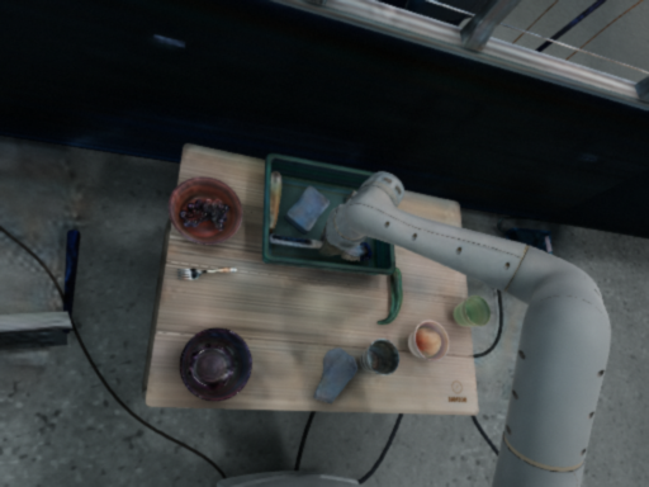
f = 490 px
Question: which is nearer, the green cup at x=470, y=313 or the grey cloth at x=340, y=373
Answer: the grey cloth

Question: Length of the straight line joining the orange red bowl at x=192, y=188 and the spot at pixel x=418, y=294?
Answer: 620mm

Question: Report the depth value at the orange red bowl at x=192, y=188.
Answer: 1106mm

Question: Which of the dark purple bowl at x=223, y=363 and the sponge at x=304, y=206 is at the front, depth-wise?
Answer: the dark purple bowl

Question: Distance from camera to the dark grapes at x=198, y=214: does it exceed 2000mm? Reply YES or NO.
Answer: NO

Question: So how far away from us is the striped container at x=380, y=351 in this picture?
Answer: 1152mm

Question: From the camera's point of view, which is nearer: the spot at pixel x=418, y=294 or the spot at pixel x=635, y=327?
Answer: the spot at pixel x=418, y=294

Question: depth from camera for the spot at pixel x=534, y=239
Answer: 2047mm

